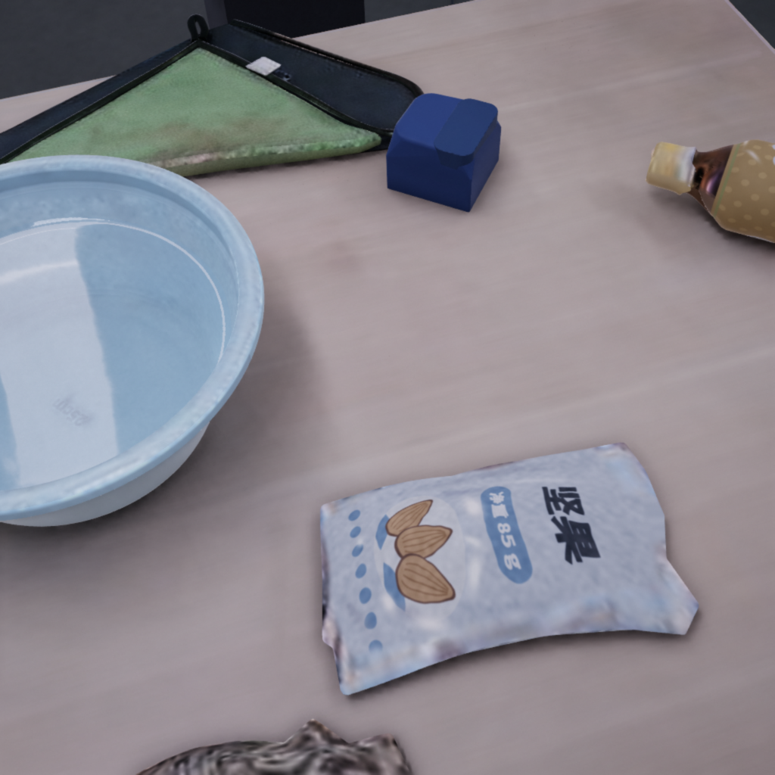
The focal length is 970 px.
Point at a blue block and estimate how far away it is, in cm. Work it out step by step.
Location: (437, 131)
Endpoints: (429, 200), (459, 98)
Size in pixels = √((459 - 429)² + (200 - 98)²) = 106 px
True size ≈ 7.6 cm
Depth = focal length · true size / size in pixels = 970 · 7.6 / 106 = 69.5 cm
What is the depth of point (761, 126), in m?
0.758
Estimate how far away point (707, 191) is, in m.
0.665
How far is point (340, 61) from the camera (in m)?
0.810
